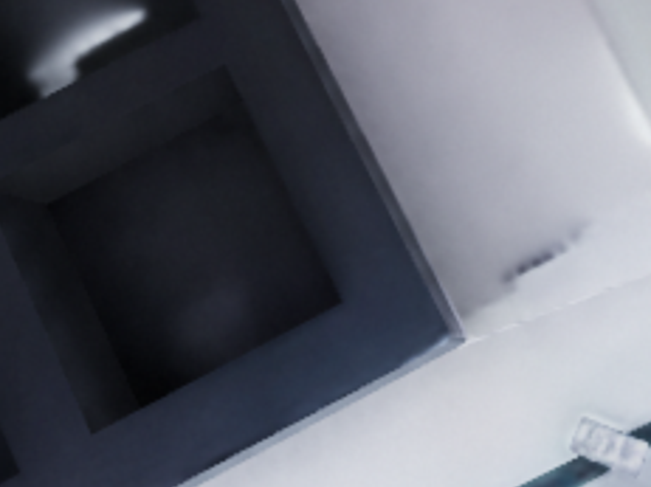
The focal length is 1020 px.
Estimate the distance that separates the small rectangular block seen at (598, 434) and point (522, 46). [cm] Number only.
9.7
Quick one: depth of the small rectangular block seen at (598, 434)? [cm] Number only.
24.2
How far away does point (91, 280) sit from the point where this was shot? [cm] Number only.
25.9
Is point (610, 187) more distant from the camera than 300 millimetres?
no
